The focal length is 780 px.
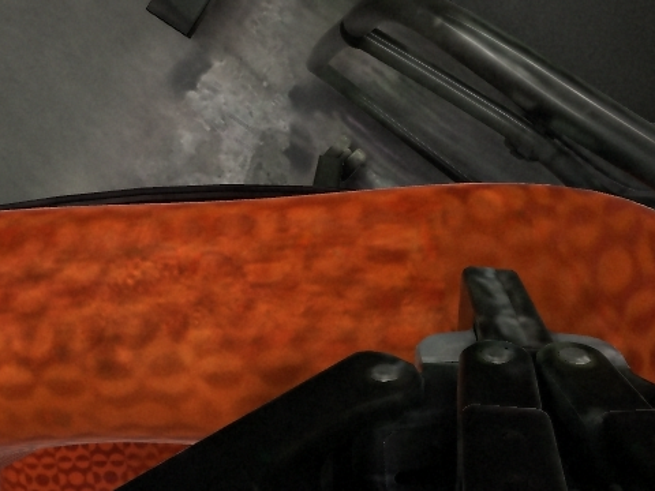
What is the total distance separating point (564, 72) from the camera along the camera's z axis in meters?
0.49

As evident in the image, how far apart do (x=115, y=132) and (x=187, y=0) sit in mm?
232

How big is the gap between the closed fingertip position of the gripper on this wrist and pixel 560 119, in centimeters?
35.2

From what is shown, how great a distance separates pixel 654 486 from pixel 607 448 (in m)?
0.01

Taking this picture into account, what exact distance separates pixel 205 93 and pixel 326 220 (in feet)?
3.22

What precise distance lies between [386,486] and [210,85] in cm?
109.9

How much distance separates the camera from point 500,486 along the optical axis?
88mm

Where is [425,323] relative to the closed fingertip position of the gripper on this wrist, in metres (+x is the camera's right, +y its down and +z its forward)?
(-0.006, 0.009, 0.056)

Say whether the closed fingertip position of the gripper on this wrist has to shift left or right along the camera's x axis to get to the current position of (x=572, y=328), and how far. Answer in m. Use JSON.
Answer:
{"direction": "right", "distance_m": 0.038}

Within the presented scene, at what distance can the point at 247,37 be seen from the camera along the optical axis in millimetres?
1161

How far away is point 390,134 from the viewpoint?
3.827 feet

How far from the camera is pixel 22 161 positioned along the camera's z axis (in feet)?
3.88

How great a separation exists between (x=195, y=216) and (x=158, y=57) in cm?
99.6

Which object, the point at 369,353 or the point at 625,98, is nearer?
the point at 369,353

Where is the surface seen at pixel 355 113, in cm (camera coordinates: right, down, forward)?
(4.2, -19.7, 116.6)

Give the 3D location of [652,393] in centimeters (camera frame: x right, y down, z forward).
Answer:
(5.1, 2.3, 12.5)

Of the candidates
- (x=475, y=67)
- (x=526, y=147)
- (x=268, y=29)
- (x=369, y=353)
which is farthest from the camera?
(x=268, y=29)

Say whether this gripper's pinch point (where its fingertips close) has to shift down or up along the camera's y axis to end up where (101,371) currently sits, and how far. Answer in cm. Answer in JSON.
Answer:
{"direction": "down", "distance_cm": 2.4}

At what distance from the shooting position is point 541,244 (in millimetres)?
231

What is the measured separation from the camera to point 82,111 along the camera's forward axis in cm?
117.6

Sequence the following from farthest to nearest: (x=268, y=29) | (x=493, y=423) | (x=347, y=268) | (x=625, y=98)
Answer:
(x=268, y=29) → (x=625, y=98) → (x=347, y=268) → (x=493, y=423)

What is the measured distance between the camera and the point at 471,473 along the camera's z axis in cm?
9.1

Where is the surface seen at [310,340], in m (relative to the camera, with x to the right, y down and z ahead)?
(-0.005, 0.028, 0.227)

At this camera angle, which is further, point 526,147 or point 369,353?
point 526,147

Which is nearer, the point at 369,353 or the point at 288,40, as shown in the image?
the point at 369,353

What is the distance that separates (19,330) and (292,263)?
3.24 inches

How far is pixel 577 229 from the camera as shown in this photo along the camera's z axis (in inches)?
9.22
